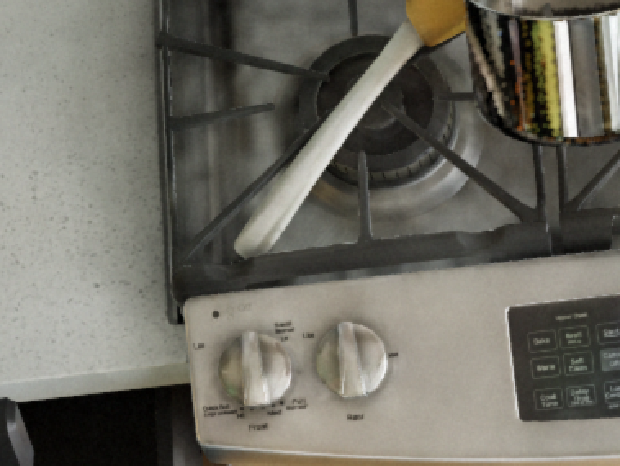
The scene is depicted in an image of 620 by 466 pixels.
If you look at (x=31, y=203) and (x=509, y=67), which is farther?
(x=31, y=203)

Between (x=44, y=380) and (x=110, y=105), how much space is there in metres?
0.221

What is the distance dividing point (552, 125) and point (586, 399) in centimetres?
20.0

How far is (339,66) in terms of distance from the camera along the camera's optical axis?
3025mm

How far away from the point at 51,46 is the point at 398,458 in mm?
430

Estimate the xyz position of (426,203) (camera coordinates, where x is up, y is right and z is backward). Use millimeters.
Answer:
(22, 85, -2990)

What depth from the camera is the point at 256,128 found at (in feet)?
9.983

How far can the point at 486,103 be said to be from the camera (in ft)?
9.413

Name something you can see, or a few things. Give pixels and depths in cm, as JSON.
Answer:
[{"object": "steel pot", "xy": [557, 64], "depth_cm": 280.9}]

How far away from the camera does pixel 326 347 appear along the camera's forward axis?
2892mm

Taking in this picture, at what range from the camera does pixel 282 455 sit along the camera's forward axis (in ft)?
9.545

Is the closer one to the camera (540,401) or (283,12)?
(540,401)

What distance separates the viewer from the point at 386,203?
117.68 inches

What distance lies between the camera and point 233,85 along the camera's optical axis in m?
3.048

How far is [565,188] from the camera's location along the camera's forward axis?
2900 millimetres

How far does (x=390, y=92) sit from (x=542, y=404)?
0.875ft

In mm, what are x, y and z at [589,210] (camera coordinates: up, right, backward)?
(16, 198, -2885)
